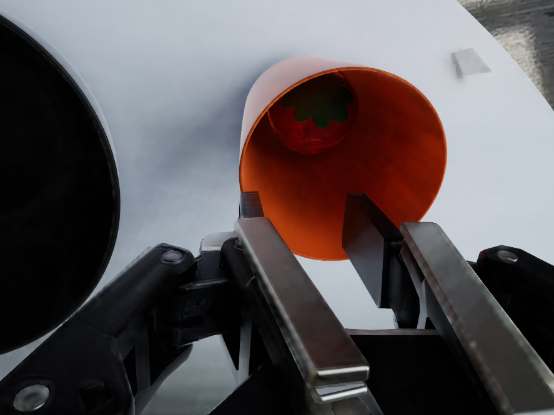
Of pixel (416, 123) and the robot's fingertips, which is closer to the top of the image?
Pixel (416, 123) is closer to the top edge than the robot's fingertips.
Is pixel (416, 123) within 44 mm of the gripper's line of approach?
No
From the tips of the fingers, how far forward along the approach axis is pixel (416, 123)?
0.03 m or so.
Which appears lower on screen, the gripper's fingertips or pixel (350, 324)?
Pixel (350, 324) is lower in the frame.
